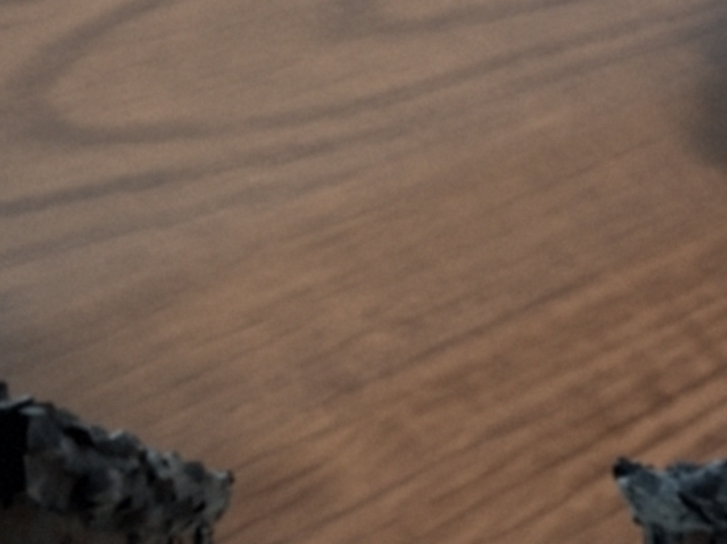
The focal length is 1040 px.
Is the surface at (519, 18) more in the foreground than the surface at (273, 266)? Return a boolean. False
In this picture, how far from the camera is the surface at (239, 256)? About 269 millimeters
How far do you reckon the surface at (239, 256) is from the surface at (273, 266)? About 9 millimeters
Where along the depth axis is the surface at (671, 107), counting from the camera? About 331 millimeters
